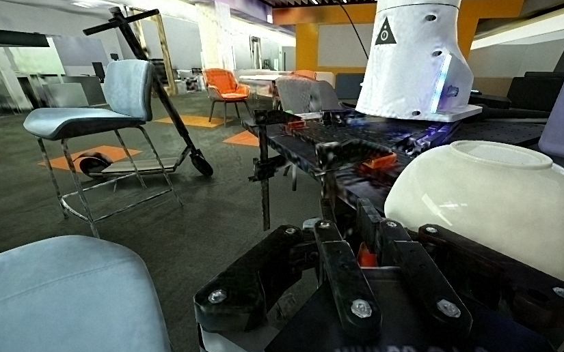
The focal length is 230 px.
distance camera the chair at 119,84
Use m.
1.525
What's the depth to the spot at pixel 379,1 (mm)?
315
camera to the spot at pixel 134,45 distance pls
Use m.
1.464
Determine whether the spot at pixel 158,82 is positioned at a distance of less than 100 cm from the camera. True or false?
false
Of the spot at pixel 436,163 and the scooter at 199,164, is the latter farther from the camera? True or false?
true
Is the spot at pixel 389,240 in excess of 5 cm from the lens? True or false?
true
